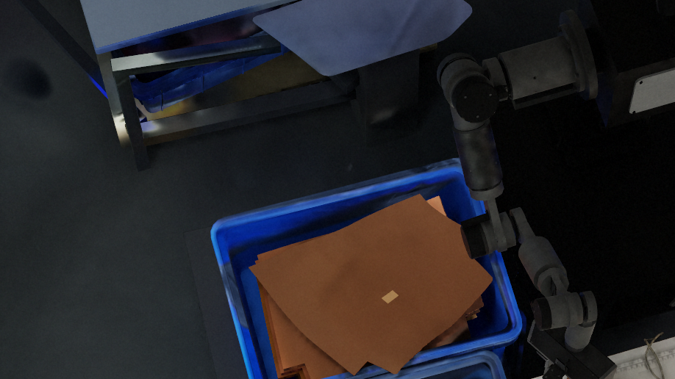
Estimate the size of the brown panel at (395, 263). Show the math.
Real size ~ 35.8 cm
Endpoints: (304, 334), (452, 220)
Size in pixels = sqrt((452 - 304)**2 + (334 - 220)**2) = 187 px
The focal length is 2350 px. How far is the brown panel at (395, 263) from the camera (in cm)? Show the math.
Distance = focal length * real size / size in pixels = 2350 * 35.8 / 187 = 449.9 cm
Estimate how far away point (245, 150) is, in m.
5.23
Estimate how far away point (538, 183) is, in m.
4.84
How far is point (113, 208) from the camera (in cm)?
517.8
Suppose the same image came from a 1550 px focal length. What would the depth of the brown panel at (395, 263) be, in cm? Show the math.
Distance = focal length * real size / size in pixels = 1550 * 35.8 / 187 = 296.7 cm
